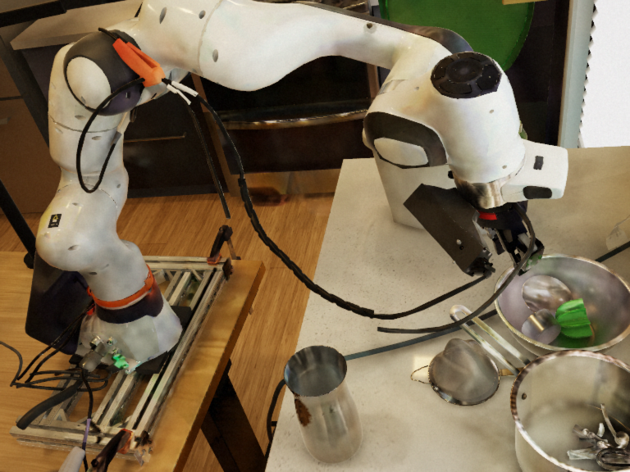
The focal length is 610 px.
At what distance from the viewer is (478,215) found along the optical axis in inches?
29.36

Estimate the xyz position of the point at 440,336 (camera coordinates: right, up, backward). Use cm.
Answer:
(19.9, -16.0, -97.5)

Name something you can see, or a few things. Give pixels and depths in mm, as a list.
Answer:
- tall metal cup (335, 422): 786 mm
- small metal strainer (464, 386): 879 mm
- metal utensil (604, 451): 770 mm
- dark cord (410, 342): 970 mm

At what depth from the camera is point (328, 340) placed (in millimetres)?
1019

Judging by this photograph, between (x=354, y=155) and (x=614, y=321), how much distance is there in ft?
6.05

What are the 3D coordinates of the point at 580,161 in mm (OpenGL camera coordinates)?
(549, 155, -1271)

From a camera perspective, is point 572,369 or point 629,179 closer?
point 572,369

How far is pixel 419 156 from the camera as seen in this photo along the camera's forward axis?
699mm

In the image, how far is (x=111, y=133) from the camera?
93.2cm

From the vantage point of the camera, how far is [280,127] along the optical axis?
8.418 feet

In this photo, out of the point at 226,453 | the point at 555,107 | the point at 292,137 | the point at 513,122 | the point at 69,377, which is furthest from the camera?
the point at 292,137

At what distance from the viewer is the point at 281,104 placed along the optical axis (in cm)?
256.3

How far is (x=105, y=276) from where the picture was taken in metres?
1.08

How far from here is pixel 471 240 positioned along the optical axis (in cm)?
71.6

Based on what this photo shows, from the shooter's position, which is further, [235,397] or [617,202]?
[235,397]

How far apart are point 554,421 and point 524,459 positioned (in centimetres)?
10.0

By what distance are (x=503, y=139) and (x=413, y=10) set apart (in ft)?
1.85

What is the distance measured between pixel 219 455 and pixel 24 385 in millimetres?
495
